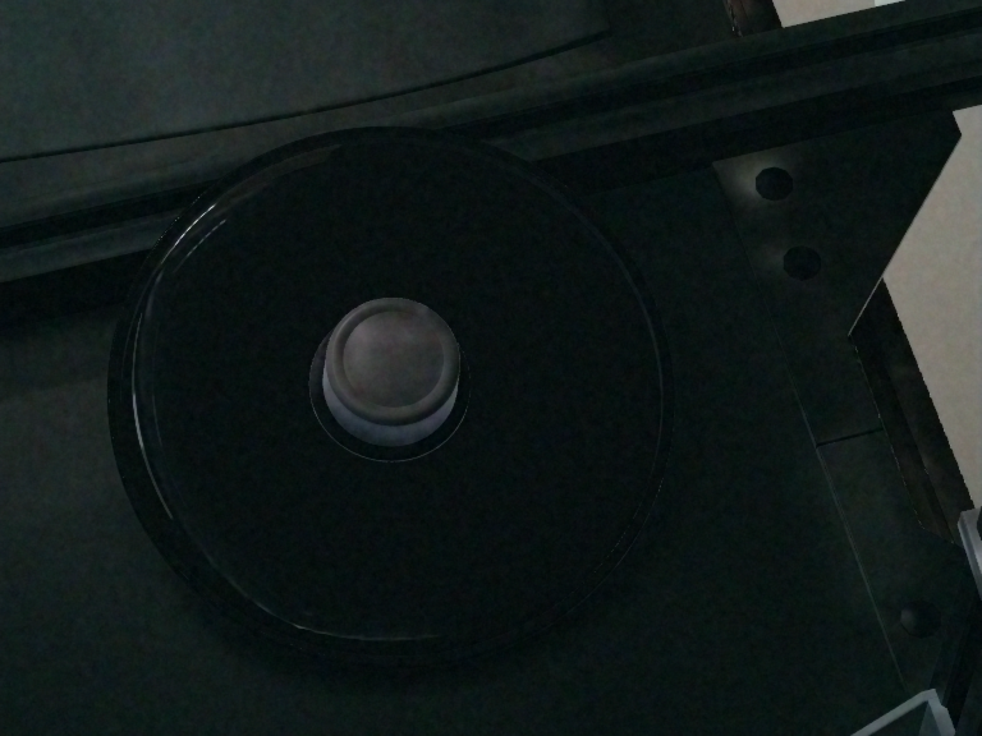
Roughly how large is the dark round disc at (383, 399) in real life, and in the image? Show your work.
Actual size ≈ 11.8 cm
Endpoints: (107, 399), (674, 399)
Size in the image = 674 − 107 = 567 px
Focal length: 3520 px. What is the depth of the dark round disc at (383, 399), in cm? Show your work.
Depth = focal length × actual size / size in the image = 3520 × 11.8 / 567 = 73.3 cm
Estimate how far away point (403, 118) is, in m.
0.763
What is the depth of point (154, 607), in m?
0.727
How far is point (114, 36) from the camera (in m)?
0.796
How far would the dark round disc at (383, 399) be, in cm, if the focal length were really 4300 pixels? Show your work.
Depth = focal length × actual size / size in the image = 4300 × 11.8 / 567 = 89.5 cm
